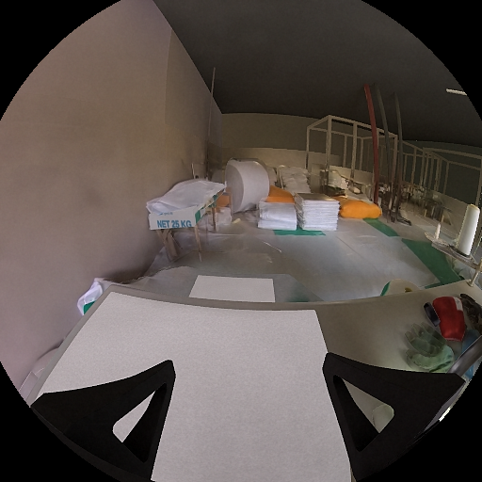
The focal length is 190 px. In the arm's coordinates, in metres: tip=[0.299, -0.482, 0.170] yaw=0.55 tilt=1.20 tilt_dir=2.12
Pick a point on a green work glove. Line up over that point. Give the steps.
Green work glove: at (426, 333)
Going straight down, the gripper lands at: (245, 415)
Gap right in the image ≈ 0.342 m
Gap up in the image ≈ 0.049 m
Image right, in the arm's axes = (cos(yaw), sin(yaw)) = (cos(0.55), sin(0.55)) = (0.853, 0.523)
Image up, in the arm's axes = (-sin(yaw), cos(yaw)) = (-0.523, 0.853)
Move = gap right * image right + gap up * image up = 0.342 * (0.853, 0.523) + 0.049 * (-0.523, 0.853) = (0.266, 0.221) m
Goal = tip + move = (0.299, -0.482) + (0.266, 0.221) = (0.565, -0.261) m
Distance to move = sqrt(0.266^2 + 0.221^2) = 0.346 m
Already lined up (within 0.02 m)? 0.346 >= 0.02, so no
